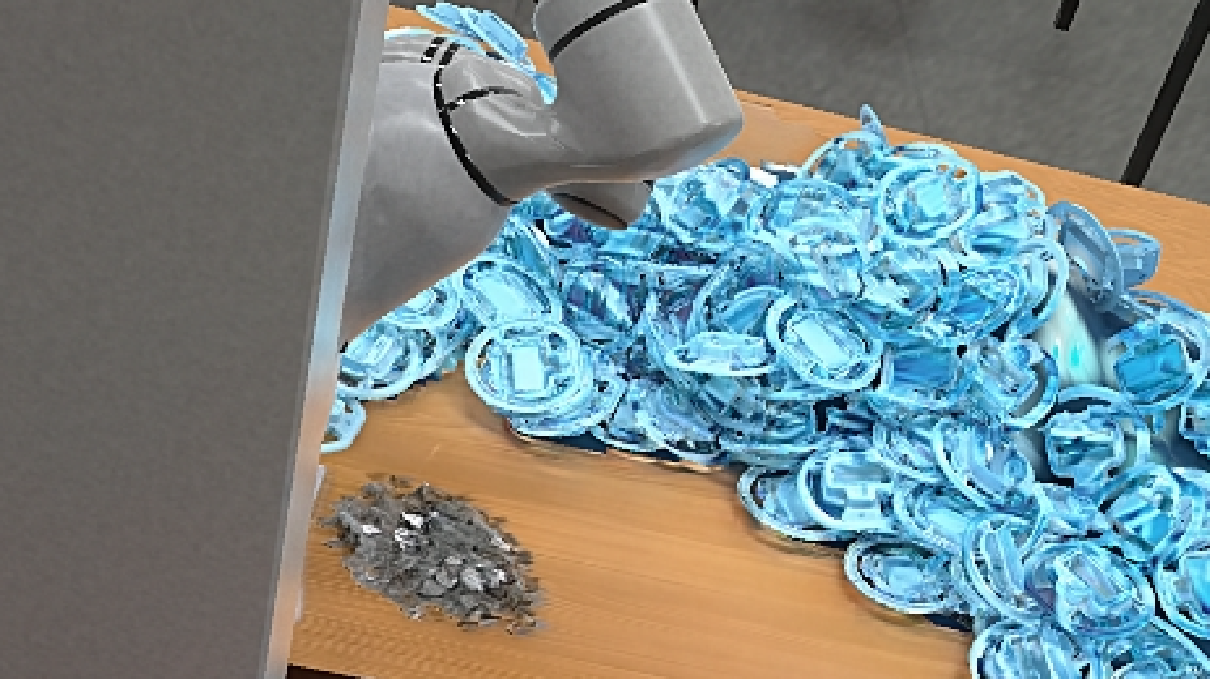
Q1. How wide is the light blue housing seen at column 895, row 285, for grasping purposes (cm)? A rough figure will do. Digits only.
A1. 8

